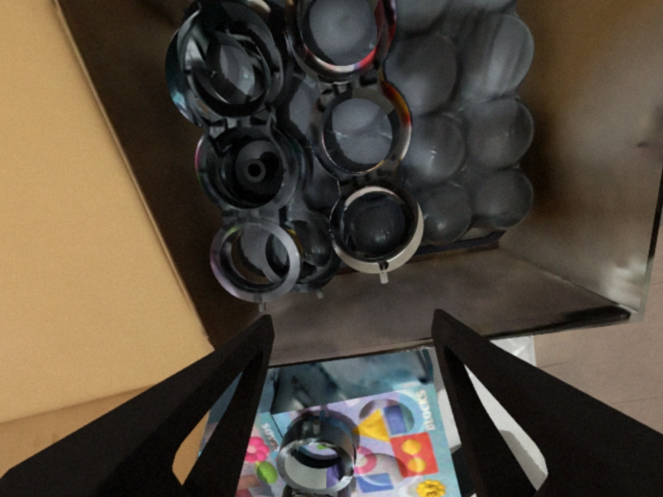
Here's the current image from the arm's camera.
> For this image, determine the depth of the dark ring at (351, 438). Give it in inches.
That's 7.8 in.
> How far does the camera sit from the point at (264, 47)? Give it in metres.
Around 0.142 m.
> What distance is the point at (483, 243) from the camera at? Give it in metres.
The depth is 0.214 m.
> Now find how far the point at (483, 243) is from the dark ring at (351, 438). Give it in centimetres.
It comes to 19.8 cm.
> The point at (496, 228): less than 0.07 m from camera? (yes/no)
No.
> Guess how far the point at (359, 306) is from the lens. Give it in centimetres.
Depth: 20.6 cm.
